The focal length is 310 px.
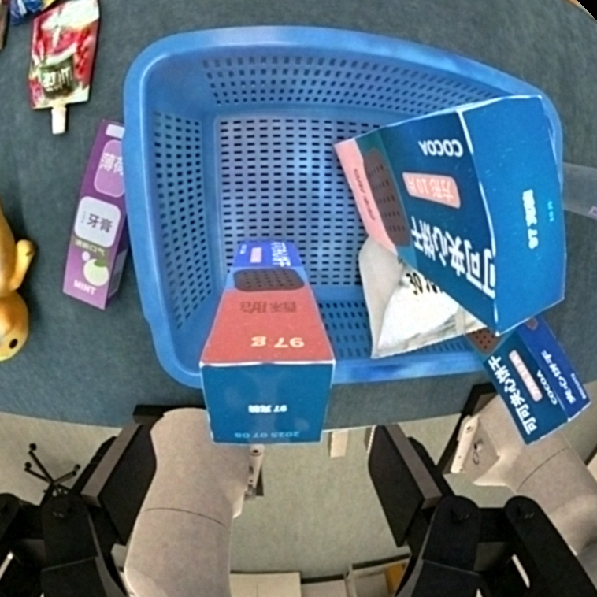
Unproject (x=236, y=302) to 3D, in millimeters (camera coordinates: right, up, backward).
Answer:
(-33, -2, -165)

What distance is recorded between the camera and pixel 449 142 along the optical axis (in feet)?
0.322

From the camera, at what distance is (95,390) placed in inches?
14.08

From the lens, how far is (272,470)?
5.090 ft

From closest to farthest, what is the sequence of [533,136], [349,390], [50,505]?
[50,505], [533,136], [349,390]

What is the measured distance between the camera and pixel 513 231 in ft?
0.329

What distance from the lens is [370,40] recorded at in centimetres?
14.9

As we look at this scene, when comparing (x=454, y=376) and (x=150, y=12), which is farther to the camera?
(x=454, y=376)

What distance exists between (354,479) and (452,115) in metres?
1.984

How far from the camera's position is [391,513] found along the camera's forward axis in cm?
7.4

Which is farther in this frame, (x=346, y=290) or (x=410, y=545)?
(x=346, y=290)

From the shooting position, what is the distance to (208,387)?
117 millimetres

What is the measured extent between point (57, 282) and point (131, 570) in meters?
0.330

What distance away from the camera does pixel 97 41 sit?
0.193m

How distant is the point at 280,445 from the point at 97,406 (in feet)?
4.149

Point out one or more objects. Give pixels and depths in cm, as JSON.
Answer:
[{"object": "cookie box", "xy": [251, 334], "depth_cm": 13.5}, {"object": "spouted pouch", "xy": [65, 72], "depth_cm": 18.5}, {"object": "clear water bottle", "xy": [581, 192], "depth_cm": 22.3}, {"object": "blue basket", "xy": [178, 83], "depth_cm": 17.4}]

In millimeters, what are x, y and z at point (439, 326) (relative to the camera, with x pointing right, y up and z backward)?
(109, -20, -223)

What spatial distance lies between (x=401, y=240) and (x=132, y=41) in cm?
31.7
